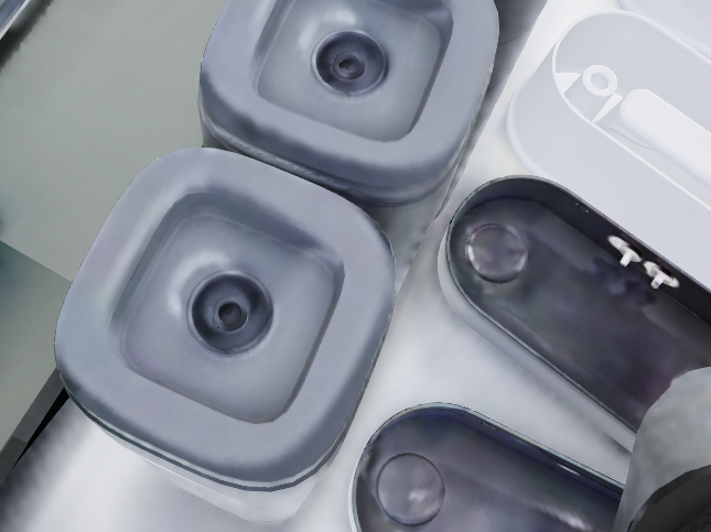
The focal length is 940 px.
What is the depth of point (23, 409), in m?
0.358
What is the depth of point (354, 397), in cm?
22.6
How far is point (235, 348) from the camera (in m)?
0.239
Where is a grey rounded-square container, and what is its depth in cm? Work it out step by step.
Location: (228, 314)
Edges: (160, 467), (291, 174)
Size in the image = √((291 − 160)² + (467 − 174)²) = 321 px
Actual size ≈ 8.0 cm
Distance from the camera = focal length × actual size ÷ size in the image = 940 × 8.0 ÷ 321 = 23.4 cm
